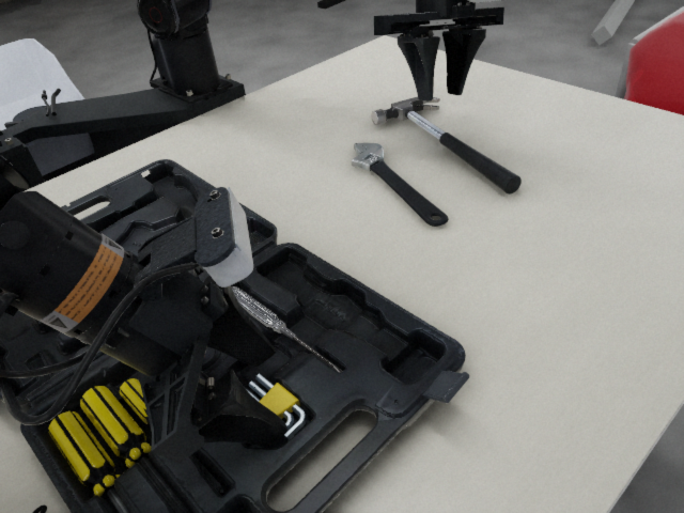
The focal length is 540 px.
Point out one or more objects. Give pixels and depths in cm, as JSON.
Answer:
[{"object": "adjustable wrench", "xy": [425, 211], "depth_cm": 57.7}]

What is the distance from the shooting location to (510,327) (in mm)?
455

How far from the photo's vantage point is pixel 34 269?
0.889ft

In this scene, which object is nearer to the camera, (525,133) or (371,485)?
(371,485)

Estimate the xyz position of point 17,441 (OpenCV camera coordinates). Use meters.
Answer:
(-0.246, 0.141, 0.410)

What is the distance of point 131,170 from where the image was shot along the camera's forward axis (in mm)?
705

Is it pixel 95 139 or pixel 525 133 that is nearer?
pixel 525 133

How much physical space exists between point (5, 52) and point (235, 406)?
3.293 ft

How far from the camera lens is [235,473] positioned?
35.1 cm

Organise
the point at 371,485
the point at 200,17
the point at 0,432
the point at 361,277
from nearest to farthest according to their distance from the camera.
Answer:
1. the point at 371,485
2. the point at 0,432
3. the point at 361,277
4. the point at 200,17

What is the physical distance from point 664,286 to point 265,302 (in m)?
0.35

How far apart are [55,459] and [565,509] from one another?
339mm

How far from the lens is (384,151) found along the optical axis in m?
0.69

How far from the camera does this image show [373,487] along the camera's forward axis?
36.1 cm

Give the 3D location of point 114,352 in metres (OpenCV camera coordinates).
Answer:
(-0.131, 0.055, 0.311)

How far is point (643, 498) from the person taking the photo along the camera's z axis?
3.499 ft

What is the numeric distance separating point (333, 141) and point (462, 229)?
0.799ft

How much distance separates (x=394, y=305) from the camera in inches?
17.94
